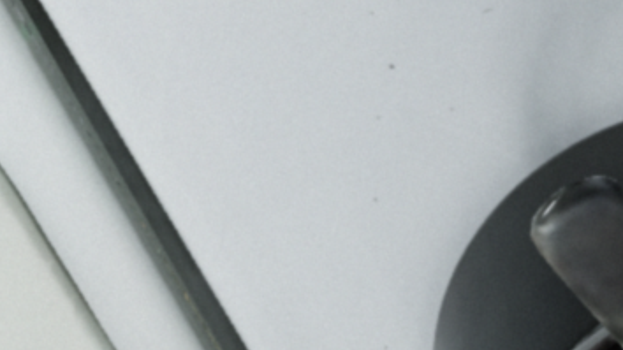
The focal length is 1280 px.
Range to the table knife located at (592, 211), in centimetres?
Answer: That's 27.4 cm.
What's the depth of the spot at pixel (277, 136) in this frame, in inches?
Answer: Approximately 17.3 in.
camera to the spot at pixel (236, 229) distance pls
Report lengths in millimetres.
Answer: Roughly 454 mm.
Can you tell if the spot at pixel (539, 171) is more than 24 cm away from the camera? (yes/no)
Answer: Yes.
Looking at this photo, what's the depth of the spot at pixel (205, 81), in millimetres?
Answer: Estimated at 432 mm.
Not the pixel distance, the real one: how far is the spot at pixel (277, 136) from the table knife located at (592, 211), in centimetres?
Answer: Best guess: 18.2 cm.
